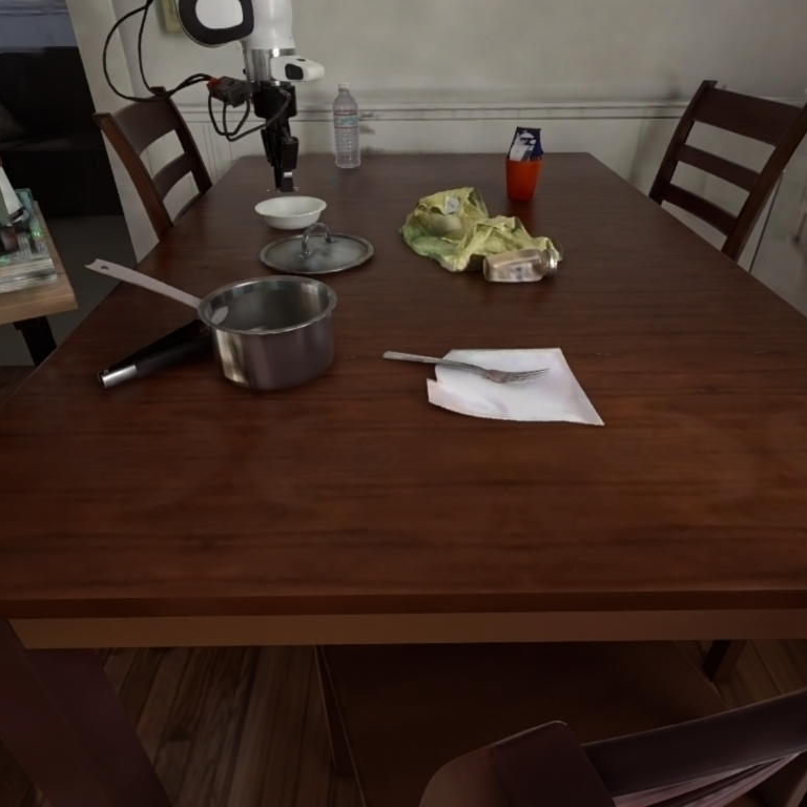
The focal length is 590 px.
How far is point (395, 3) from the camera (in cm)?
150.3
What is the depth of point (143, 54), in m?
1.563
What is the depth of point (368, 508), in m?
0.512
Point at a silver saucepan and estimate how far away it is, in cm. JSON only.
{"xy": [273, 348], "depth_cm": 63.2}
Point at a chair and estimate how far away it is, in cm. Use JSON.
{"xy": [771, 125], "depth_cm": 125.4}
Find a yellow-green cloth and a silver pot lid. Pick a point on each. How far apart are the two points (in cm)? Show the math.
Yellow-green cloth: pixel (429, 227), depth ≈ 107.4 cm
Silver pot lid: pixel (328, 251), depth ≈ 99.9 cm
Gap in the image plane ≈ 18.4 cm
Depth gap = 107.4 − 99.9 = 7.5 cm
Total distance = √(gap in the image plane² + depth gap²) = √(18.4² + 7.5²) = 19.9 cm
